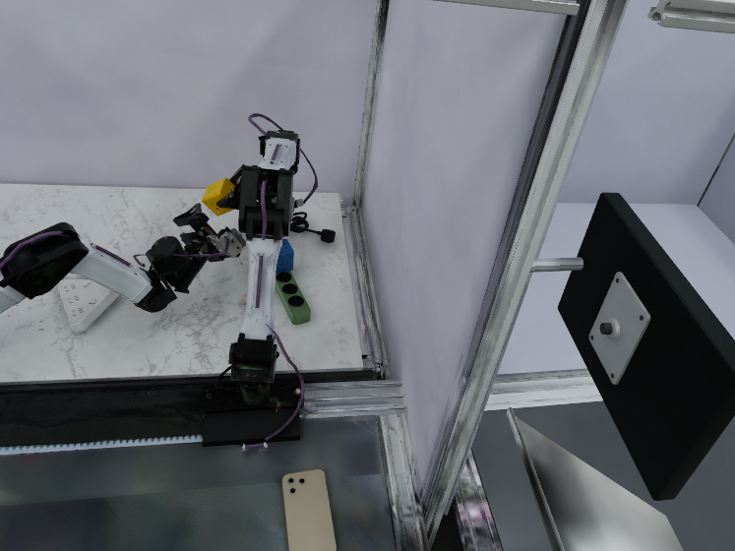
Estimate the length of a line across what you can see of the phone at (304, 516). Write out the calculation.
Physical size ≈ 7.7 cm
Opposite edges: (285, 520), (330, 513)
Apparent size = √((330 - 285)² + (520 - 513)²) = 46 px
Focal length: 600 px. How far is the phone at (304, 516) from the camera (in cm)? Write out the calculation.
Distance from the camera = focal length · physical size / apparent size = 600 · 7.7 / 46 = 100.4 cm
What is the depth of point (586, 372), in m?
1.43
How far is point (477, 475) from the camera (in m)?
1.17
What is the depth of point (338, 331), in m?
1.43
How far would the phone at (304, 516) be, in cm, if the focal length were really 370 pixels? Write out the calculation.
Distance from the camera = focal length · physical size / apparent size = 370 · 7.7 / 46 = 61.9 cm
